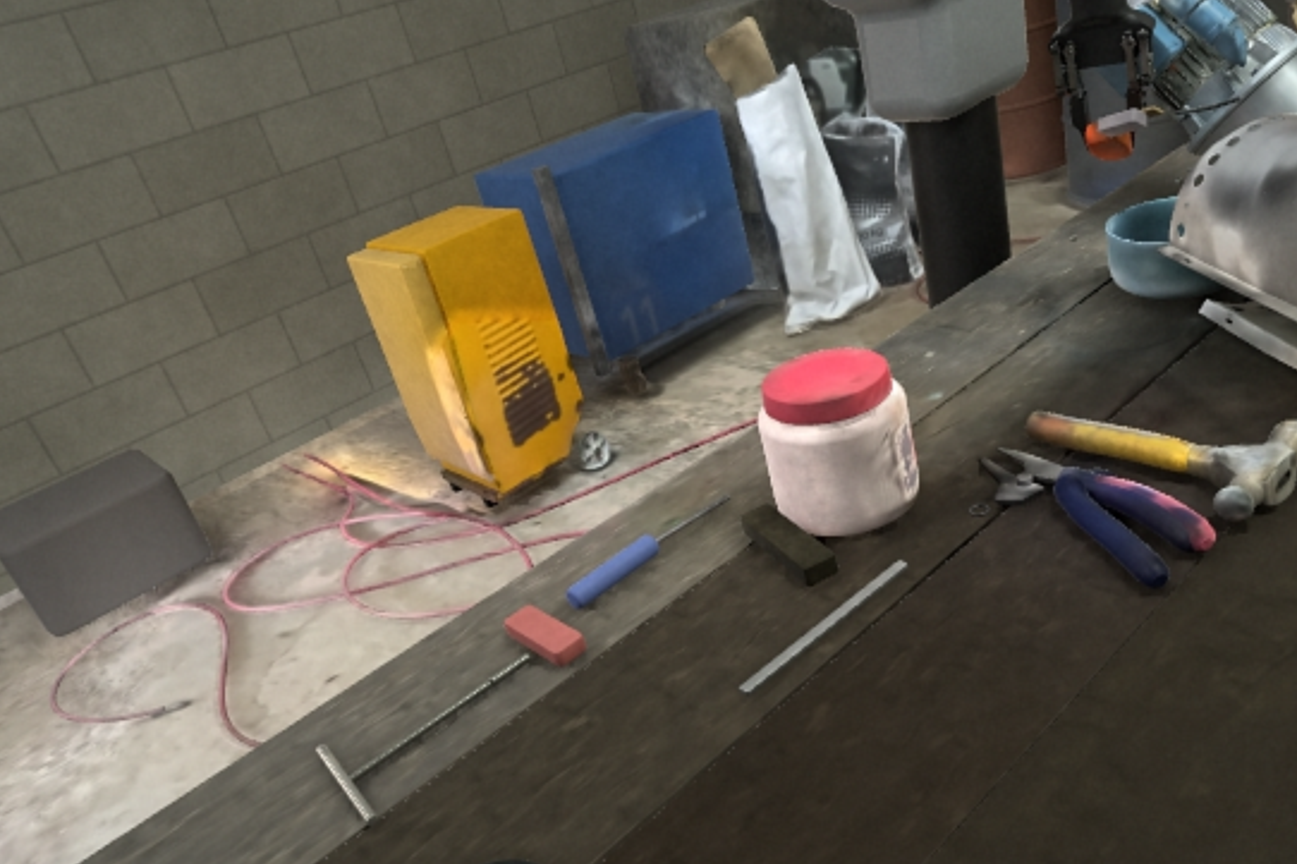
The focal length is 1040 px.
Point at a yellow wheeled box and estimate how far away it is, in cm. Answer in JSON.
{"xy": [501, 350], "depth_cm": 271.8}
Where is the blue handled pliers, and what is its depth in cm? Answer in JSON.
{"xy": [1192, 530], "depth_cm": 68.6}
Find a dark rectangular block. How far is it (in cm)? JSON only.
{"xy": [802, 561], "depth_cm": 76.6}
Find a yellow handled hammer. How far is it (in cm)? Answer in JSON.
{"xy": [1291, 448], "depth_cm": 73.1}
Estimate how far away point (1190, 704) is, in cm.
58.5
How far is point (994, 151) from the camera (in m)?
1.445
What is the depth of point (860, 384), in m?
0.764
